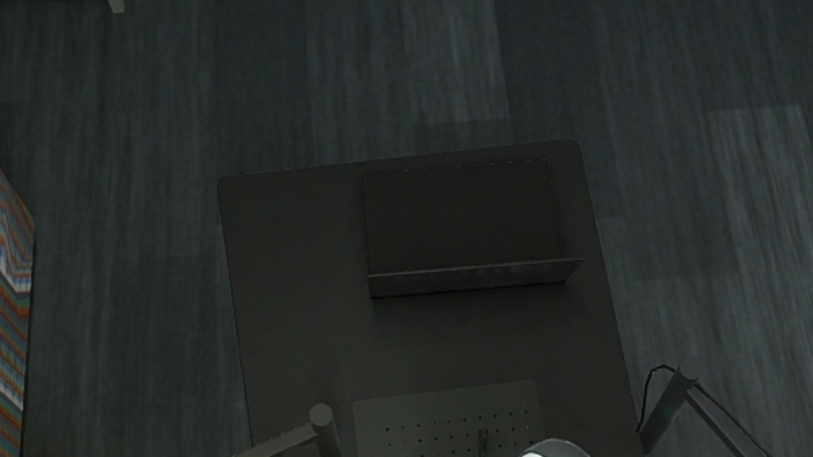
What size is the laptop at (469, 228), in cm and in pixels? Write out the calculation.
True span ~ 33.8 cm
Endpoints: (366, 237), (557, 221)
Apparent span = sqrt((557 - 366)**2 + (237 - 221)**2) = 192 px
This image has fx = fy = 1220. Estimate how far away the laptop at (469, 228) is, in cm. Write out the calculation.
Depth = focal length * true span / apparent span = 1220 * 33.8 / 192 = 214.8 cm
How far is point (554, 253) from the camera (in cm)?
213.3
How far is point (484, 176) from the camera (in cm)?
220.0
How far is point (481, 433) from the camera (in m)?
1.970
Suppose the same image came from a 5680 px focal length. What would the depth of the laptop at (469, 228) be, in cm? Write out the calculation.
Depth = focal length * true span / apparent span = 5680 * 33.8 / 192 = 999.9 cm
